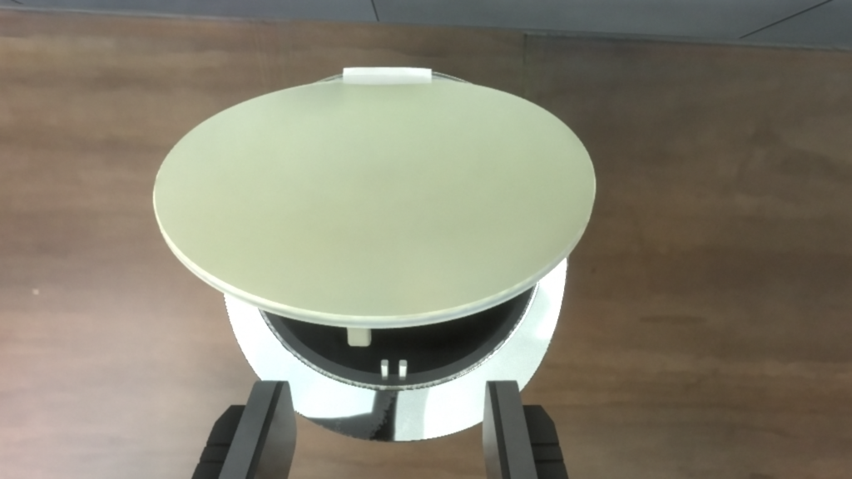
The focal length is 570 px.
[INFO] lateral correction for the surface at 443,37: right
[INFO] lateral correction for the surface at 656,143: right
[INFO] lateral correction for the surface at 661,254: right
[INFO] wrist-cam vertical offset from the gripper axis to the surface at 443,37: up by 0.033 m
[INFO] gripper advance to level with the surface at 661,254: 0.203 m
